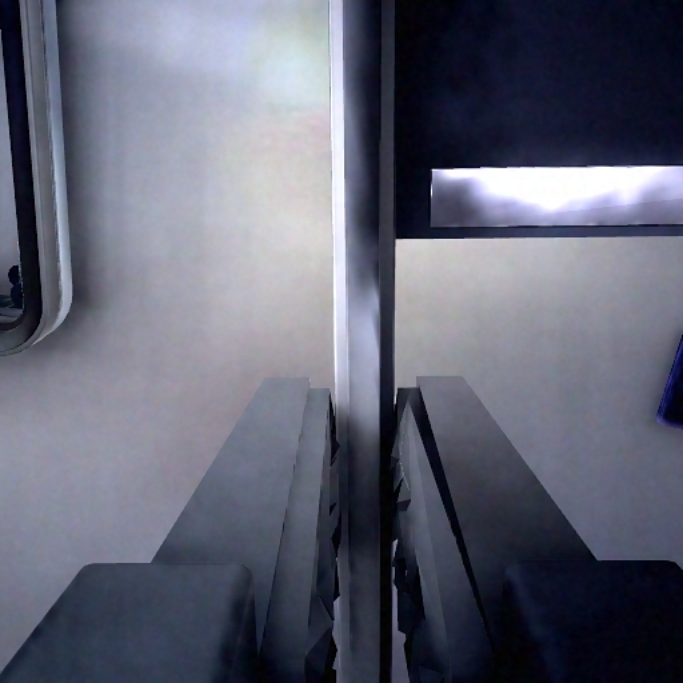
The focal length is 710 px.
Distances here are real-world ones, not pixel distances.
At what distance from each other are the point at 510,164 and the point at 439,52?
0.011 m

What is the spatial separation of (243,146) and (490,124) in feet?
0.315

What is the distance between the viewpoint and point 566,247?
0.153m

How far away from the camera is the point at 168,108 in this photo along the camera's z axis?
14.7 cm

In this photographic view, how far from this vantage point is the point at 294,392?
2.54 inches

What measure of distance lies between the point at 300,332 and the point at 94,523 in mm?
70

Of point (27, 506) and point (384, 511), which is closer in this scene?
point (384, 511)

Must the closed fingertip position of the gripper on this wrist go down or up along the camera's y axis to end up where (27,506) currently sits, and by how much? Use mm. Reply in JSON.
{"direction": "down", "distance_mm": 28}

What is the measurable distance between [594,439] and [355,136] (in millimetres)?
128

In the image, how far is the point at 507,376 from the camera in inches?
6.33

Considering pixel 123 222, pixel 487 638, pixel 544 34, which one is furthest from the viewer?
pixel 123 222

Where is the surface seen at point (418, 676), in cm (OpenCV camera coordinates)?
(0.5, 2.1, 4.5)

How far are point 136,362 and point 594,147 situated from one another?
0.402 ft

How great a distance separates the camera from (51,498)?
0.170 m

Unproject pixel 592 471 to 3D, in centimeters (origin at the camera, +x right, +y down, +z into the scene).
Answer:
(5.9, 3.0, 16.6)

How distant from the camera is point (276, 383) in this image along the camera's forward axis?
6.7cm

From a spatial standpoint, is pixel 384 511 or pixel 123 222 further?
pixel 123 222

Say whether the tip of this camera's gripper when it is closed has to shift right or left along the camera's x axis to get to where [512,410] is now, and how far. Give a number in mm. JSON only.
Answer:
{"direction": "right", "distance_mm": 37}

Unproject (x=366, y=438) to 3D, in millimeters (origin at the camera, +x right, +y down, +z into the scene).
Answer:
(2, 9, 63)

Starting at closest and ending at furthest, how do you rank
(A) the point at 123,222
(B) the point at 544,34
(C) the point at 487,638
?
(C) the point at 487,638 → (B) the point at 544,34 → (A) the point at 123,222

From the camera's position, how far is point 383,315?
62 mm

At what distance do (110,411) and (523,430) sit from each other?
3.76 inches

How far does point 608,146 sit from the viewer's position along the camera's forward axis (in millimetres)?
62

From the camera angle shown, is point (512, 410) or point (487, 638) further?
point (512, 410)

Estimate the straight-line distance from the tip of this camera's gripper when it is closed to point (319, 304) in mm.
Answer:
90

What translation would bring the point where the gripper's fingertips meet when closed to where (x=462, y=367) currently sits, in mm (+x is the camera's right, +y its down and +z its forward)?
(25, -5, 90)

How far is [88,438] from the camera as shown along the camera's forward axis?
0.166 metres
